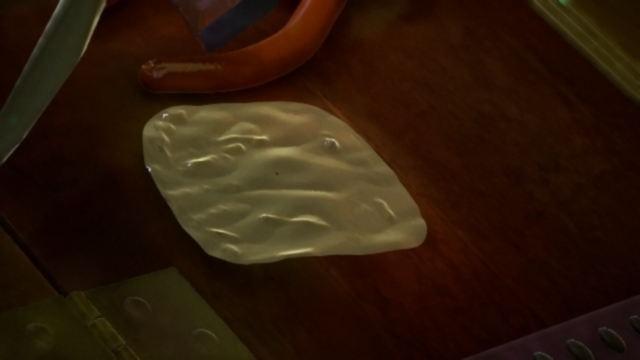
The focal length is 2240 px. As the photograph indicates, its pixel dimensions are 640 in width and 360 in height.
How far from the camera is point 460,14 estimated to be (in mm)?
632

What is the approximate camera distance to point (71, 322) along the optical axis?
0.463 m

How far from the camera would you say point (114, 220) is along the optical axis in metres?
0.496

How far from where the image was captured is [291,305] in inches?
19.63

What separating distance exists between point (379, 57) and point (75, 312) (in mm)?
158

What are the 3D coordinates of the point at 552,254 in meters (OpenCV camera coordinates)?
(0.058, 0.018, 0.557)

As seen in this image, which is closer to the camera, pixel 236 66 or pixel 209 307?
pixel 209 307

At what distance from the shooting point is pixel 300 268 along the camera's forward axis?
1.674ft

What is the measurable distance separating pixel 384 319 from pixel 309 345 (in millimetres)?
25

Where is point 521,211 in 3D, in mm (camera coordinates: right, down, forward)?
(51, 8, 566)

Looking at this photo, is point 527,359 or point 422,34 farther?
point 422,34

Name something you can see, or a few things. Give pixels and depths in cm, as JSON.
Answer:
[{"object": "clear wrapper", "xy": [216, 182], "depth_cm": 51.6}, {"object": "pliers", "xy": [287, 42], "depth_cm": 56.1}]

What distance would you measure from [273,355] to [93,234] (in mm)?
48

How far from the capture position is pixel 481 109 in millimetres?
597

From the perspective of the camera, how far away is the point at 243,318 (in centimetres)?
48.8

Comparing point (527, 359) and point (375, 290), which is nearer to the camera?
point (527, 359)

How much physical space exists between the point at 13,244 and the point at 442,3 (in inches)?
7.72

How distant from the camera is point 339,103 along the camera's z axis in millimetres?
570
